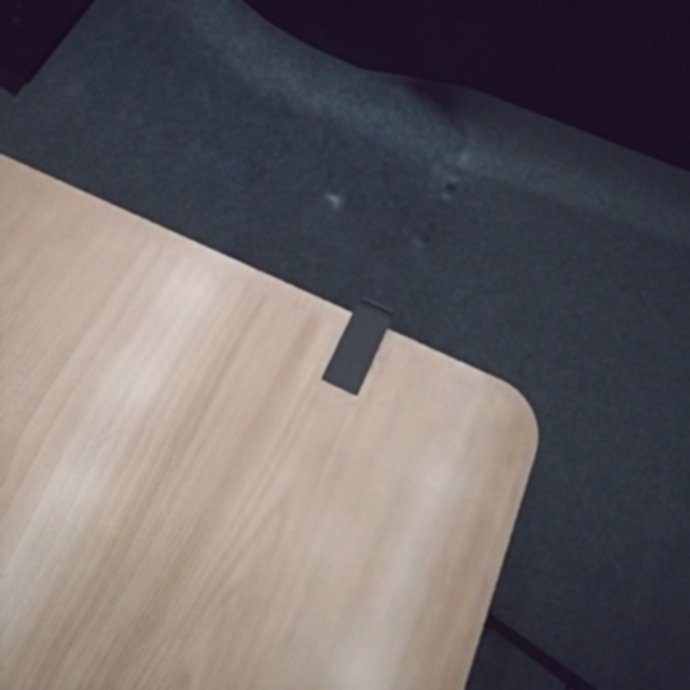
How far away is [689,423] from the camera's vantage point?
0.809 meters

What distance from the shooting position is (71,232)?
8.31 inches

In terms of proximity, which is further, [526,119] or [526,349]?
[526,119]

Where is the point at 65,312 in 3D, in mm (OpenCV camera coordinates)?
(-148, -17, 200)

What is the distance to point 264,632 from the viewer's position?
17.0 centimetres

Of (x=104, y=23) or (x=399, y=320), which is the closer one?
(x=399, y=320)

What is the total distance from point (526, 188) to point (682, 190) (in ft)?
1.348

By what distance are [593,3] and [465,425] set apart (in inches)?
32.10

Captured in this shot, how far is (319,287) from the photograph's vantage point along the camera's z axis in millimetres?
832

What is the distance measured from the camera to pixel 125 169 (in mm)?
873

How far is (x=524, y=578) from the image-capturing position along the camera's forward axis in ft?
2.346

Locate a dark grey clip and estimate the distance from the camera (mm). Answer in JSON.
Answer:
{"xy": [345, 370], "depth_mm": 199}

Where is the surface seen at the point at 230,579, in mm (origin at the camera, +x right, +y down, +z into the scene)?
(-53, 109, 175)

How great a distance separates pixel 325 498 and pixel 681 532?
0.937 metres

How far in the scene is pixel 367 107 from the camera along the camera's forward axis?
959 millimetres

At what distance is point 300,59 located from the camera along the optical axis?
98.2 centimetres

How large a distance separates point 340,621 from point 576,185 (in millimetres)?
1094

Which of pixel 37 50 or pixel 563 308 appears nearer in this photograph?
pixel 563 308
